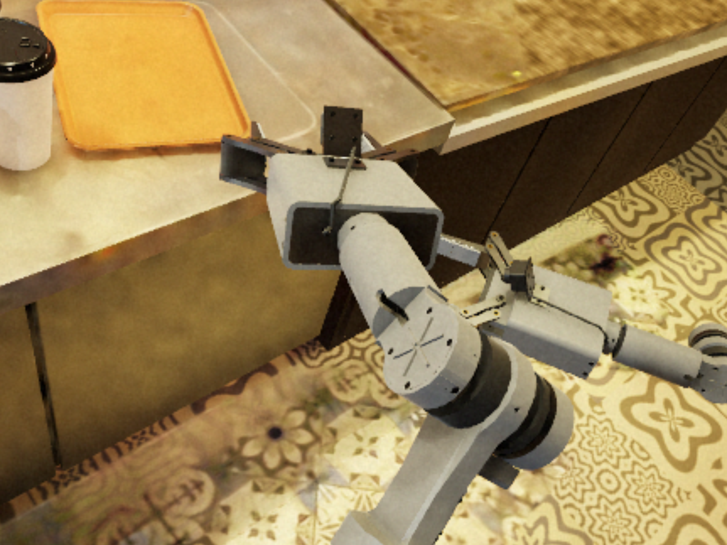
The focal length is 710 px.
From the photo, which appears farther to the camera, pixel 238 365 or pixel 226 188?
pixel 238 365

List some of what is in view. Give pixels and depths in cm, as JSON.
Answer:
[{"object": "orange tray", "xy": [135, 48], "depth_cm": 98.8}, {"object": "white cup", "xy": [5, 112], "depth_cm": 73.3}]

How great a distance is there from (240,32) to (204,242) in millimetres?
317

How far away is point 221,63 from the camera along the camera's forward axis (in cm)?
99.0

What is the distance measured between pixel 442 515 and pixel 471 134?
896 mm

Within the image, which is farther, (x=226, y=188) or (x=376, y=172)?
(x=226, y=188)

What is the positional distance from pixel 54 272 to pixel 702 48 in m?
1.417

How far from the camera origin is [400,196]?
17.56 inches

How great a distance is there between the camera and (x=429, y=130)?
1.042m

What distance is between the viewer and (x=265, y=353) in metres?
1.489

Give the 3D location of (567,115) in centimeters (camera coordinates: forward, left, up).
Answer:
(157.9, -45.5, 35.0)

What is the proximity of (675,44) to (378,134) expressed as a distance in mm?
883

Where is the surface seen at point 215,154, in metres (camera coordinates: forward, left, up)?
(0.896, 0.184, 0.147)

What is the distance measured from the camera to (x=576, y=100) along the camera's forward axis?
129.9 cm

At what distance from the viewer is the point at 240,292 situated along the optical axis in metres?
1.236

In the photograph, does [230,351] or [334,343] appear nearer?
[230,351]

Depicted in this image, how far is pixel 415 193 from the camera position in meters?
0.457

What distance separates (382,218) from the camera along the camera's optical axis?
42.6 cm
